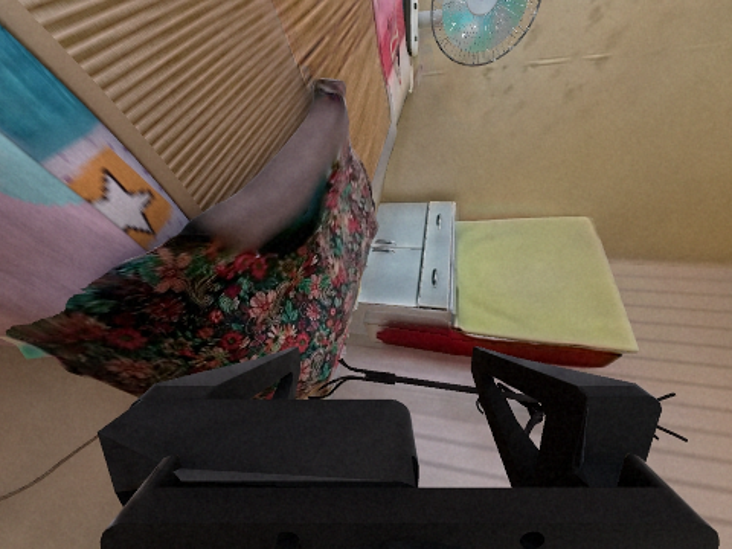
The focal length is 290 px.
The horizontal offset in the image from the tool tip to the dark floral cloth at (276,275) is 4.0in left.
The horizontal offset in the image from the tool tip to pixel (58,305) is 8.0in left.
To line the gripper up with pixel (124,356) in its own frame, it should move 7.9in left and 1.5in down.
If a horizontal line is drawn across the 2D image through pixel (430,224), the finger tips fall below it.
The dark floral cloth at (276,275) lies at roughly 11.2in from the camera.
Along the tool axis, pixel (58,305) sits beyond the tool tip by 1.3in.
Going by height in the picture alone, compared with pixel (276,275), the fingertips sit lower.
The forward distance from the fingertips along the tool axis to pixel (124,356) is 2.6in.
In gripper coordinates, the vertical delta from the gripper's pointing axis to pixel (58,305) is 0.6in up.
